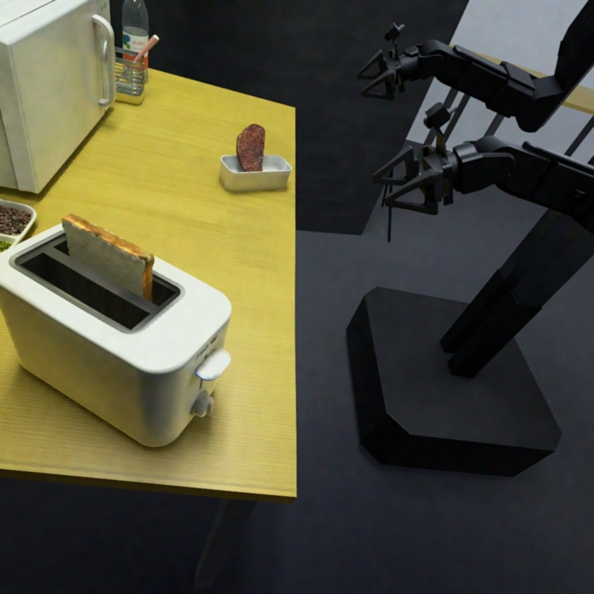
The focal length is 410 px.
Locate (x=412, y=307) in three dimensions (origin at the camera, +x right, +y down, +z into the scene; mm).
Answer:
(436, 40, 1541)

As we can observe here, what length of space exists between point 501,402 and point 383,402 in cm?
42.2

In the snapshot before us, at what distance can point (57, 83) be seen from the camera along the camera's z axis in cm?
69.5

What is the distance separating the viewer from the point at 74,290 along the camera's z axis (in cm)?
44.7

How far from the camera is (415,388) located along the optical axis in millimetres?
1272

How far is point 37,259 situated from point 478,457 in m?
1.302

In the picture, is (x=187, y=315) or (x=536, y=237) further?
(x=536, y=237)

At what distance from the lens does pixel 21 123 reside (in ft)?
2.022

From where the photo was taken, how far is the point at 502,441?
121.7 cm

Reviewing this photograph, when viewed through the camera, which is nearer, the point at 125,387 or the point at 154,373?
the point at 154,373

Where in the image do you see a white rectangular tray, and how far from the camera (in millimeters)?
[277,165], 967 millimeters

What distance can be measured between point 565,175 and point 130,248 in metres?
0.641

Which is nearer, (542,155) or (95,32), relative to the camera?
(542,155)

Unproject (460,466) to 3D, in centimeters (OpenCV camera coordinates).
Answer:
(52.4, 54.2, 131.2)

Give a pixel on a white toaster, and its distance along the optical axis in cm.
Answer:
[170, 377], 37.6 cm

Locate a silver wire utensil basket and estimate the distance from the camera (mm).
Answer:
[126,93], 1053 mm

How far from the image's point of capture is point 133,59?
3.579ft

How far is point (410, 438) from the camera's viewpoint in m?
1.170

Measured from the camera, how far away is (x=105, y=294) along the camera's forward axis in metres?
0.424
